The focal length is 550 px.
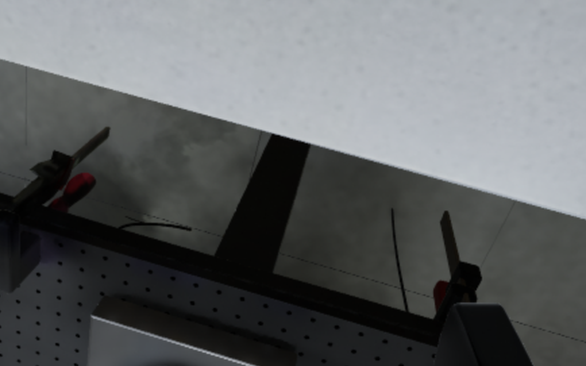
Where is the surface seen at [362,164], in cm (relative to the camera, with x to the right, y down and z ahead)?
(15.7, -4.3, 127.9)

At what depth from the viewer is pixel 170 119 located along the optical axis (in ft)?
4.23

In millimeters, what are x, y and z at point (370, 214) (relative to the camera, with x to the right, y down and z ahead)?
(184, 75, 1336)

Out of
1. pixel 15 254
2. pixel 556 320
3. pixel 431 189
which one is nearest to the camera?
pixel 15 254

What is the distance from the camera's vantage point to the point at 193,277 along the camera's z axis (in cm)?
55.7

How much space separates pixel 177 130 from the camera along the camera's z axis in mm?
1299

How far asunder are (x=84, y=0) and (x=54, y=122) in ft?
3.68

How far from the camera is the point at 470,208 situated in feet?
4.25

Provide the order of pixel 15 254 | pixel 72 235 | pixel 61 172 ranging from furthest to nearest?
pixel 61 172, pixel 72 235, pixel 15 254

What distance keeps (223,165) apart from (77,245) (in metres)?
0.78

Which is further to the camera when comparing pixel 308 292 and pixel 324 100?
pixel 308 292

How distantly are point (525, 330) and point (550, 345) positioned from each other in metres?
0.08

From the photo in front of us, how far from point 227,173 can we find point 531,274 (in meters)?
0.76

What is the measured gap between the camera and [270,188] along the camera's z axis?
0.85 metres

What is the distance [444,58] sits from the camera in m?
0.31

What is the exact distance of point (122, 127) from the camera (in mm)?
1314

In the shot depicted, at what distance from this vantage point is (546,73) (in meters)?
0.31

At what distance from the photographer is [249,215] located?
0.77 m

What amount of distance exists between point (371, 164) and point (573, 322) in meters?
0.64

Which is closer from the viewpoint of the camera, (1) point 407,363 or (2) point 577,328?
(1) point 407,363

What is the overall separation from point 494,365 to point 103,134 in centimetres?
69.5

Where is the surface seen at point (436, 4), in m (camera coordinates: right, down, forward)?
(0.075, -0.093, 0.296)

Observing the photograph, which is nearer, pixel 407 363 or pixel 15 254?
pixel 15 254
